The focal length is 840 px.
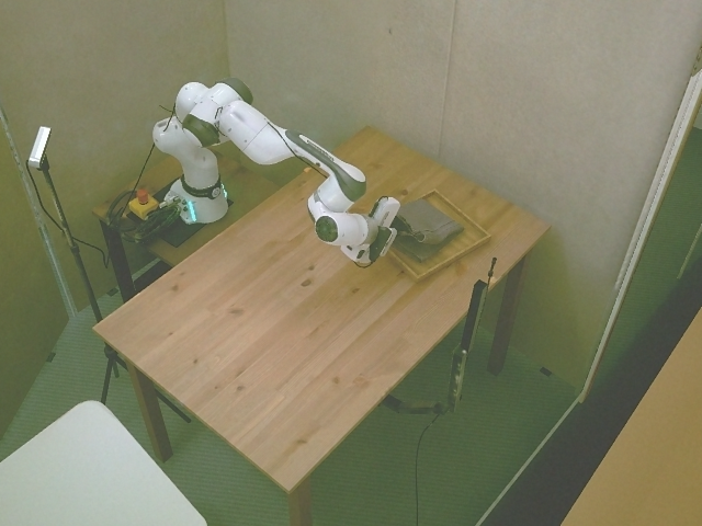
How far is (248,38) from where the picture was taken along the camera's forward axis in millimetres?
3037

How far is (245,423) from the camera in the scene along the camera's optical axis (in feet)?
6.90

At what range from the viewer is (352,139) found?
285.6cm

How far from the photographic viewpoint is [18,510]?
6.313 ft

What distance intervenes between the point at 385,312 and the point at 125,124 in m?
1.23

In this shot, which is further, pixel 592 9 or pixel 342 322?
pixel 342 322

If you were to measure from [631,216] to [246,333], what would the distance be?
1.14 m

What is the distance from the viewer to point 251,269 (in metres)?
2.45

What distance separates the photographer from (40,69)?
2.55m

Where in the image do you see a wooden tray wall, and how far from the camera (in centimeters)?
(461, 214), 258.9 centimeters

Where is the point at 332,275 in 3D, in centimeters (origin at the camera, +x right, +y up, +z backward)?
(-5.3, -3.7, -243.9)

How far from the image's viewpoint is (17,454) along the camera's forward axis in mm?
2019

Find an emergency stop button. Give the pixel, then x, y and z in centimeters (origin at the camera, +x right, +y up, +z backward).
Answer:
(146,201), at (-67.2, 20.4, -275.9)

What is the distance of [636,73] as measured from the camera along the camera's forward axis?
2.13 m

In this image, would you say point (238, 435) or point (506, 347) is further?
point (506, 347)

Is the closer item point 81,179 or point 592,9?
point 592,9

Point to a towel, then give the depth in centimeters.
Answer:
(418,229), 243.9 centimeters

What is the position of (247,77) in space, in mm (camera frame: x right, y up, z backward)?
(-392, 703, -3175)

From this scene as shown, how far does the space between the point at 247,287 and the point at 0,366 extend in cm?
97.9

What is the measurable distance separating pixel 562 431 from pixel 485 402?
28.2 cm
